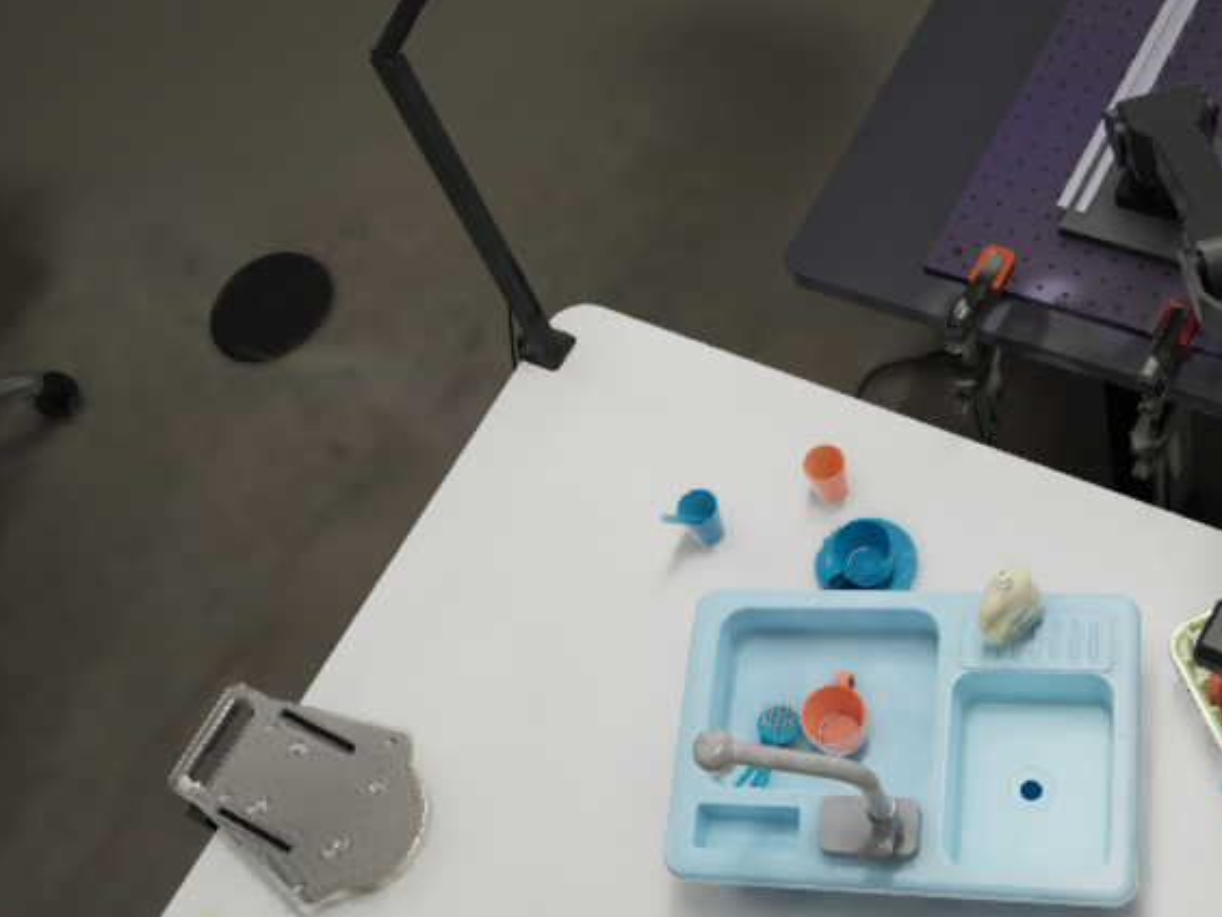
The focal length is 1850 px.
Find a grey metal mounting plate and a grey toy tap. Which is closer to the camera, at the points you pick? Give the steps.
Grey metal mounting plate: at (304, 798), depth ~ 178.0 cm
Grey toy tap: at (887, 835), depth ~ 147.7 cm
Depths: 147.7 < 178.0
Closer: grey toy tap
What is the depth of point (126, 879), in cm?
256.8
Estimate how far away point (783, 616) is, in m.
1.669
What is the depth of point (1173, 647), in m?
1.579
